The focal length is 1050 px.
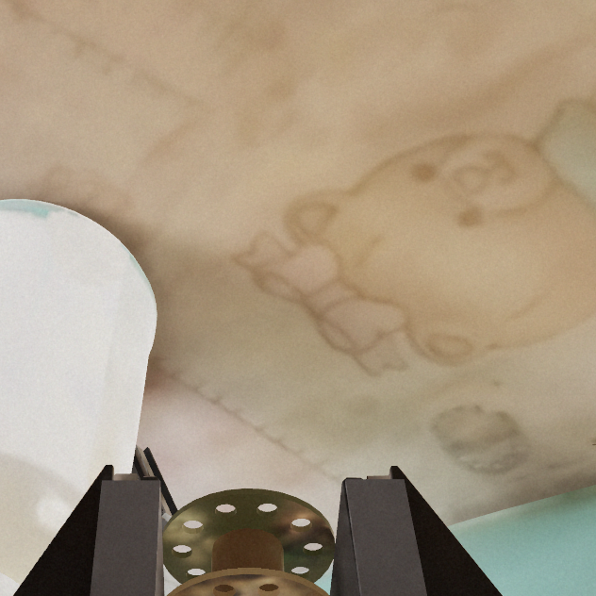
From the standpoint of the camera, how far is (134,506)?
0.351 feet

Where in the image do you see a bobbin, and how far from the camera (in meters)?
(252, 580), 0.114 meters

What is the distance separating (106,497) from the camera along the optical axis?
108mm

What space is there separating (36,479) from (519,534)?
0.16 metres

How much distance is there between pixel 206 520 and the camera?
0.406 feet

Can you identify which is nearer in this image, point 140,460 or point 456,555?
point 456,555

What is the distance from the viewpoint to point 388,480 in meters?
0.11

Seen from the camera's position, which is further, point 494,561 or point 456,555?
point 494,561

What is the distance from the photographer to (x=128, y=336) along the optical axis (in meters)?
0.22

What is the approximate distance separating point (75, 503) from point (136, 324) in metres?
0.05

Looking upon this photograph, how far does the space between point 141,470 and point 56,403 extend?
4.1cm

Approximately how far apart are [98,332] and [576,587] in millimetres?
140

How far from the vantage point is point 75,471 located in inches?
7.37

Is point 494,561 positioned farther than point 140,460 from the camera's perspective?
Yes

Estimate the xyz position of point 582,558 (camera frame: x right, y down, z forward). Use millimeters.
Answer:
(70, 64, 279)

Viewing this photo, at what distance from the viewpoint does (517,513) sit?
0.977 ft

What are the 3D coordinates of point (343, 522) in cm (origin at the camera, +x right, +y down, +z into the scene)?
(0.4, 2.3, 11.2)

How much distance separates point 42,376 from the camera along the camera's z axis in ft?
0.64
